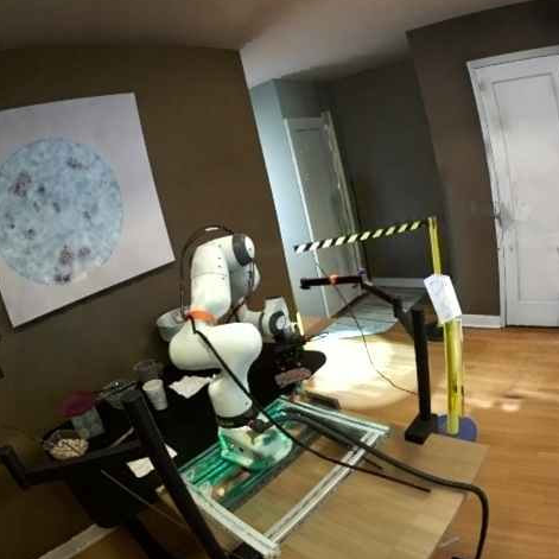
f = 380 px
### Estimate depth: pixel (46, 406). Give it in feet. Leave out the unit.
4.7

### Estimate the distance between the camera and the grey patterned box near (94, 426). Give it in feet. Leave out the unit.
4.5

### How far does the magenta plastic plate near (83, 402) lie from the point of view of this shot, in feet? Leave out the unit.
4.7

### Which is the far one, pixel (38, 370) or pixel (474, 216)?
pixel (474, 216)

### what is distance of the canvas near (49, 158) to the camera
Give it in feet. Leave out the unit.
4.6

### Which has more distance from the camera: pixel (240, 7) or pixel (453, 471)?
pixel (240, 7)

